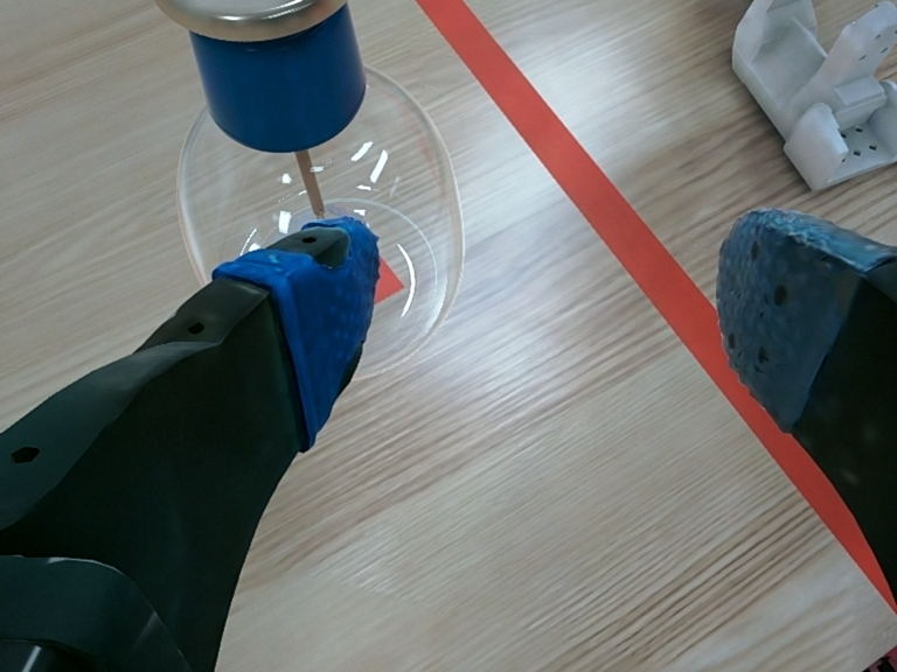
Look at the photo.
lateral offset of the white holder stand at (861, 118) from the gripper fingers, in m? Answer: Compared with the fingertips, the white holder stand at (861, 118) sits off to the side by 0.155 m right.
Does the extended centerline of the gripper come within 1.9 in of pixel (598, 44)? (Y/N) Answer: N
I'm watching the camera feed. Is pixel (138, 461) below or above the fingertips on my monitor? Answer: In the photo, pixel (138, 461) is below the fingertips.
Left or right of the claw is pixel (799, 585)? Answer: Relative to the end effector, pixel (799, 585) falls on the right.
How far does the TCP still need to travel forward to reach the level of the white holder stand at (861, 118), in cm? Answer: The fingertips would draw level with the white holder stand at (861, 118) after a forward move of 19.8 cm.
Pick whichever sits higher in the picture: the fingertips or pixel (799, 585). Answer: The fingertips are higher in the picture.
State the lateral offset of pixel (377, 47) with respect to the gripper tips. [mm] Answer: To line the gripper up with pixel (377, 47), it needs to move 58 mm left.
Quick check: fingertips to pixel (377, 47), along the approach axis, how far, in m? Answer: The approach-axis offset between the TCP and pixel (377, 47) is 0.240 m.
